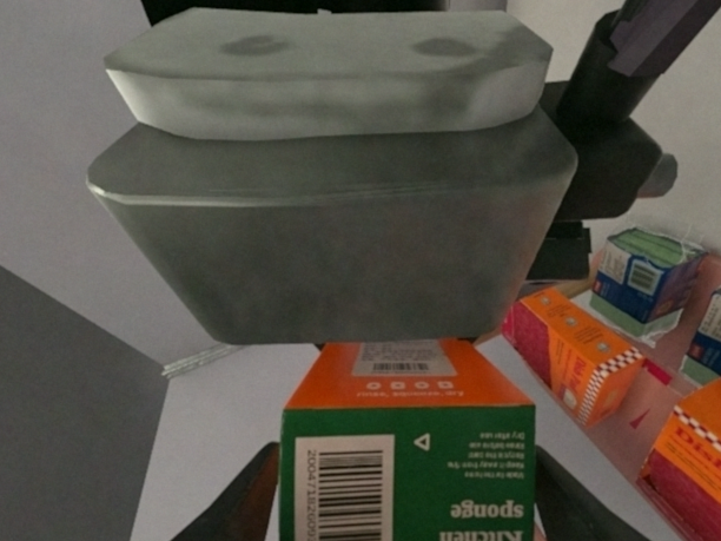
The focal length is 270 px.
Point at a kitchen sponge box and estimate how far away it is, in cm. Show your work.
Position in the image: (443, 441)
Endpoints: (279, 463), (535, 453)
Span in pixels = sqrt((535 - 279)**2 + (463 - 453)**2) = 256 px
Physical span ~ 6.9 cm
Depth = focal length * physical span / span in pixels = 270 * 6.9 / 256 = 7.3 cm
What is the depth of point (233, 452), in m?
0.556
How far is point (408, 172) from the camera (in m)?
0.022
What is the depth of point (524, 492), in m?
0.075
